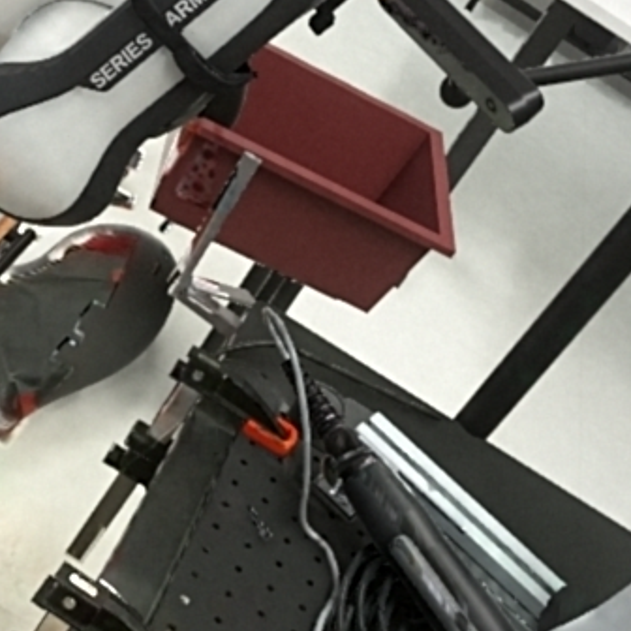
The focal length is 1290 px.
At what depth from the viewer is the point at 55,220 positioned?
700 mm

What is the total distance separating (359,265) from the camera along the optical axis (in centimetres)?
169.8

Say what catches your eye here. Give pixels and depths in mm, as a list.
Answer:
- black cylinder (464, 607): 852 mm

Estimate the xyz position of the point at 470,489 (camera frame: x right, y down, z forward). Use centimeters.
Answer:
(12.8, 14.4, 107.9)

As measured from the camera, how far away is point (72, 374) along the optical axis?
6.147 feet

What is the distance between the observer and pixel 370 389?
109.6 centimetres

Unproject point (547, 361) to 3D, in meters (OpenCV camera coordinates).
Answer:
(0.193, 0.039, 1.092)

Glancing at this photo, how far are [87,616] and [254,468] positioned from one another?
0.230m

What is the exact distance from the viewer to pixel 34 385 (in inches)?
71.27

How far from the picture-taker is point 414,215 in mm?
1780

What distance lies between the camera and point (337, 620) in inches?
32.83

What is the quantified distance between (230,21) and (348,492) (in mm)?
386

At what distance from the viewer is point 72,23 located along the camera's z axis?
28.09 inches
